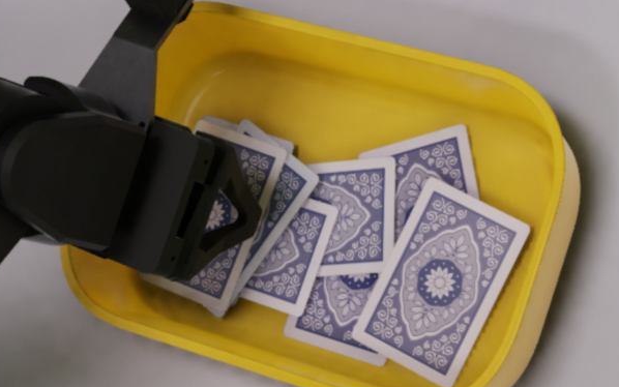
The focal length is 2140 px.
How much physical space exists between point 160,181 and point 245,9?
4.98 inches

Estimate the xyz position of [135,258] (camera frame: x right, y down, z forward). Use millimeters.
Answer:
(-77, 29, 945)

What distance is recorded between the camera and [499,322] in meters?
1.01

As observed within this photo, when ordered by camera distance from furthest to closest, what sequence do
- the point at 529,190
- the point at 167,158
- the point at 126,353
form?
the point at 126,353, the point at 529,190, the point at 167,158

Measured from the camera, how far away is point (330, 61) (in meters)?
1.05

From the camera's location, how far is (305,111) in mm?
1073

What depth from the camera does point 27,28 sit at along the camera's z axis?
1.16 metres

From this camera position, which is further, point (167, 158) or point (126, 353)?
point (126, 353)

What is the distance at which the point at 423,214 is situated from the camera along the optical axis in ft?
3.35

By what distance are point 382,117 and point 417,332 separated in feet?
0.36

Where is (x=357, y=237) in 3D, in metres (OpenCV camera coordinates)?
(0.023, 0.021, 1.040)

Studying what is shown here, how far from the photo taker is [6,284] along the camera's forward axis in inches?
44.39

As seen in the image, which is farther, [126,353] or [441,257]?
[126,353]

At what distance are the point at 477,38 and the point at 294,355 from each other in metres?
0.18

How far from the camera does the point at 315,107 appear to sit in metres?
1.07

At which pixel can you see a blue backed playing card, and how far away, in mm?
[366,243], 1037 mm

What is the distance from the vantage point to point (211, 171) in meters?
0.97

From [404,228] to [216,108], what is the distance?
0.13m
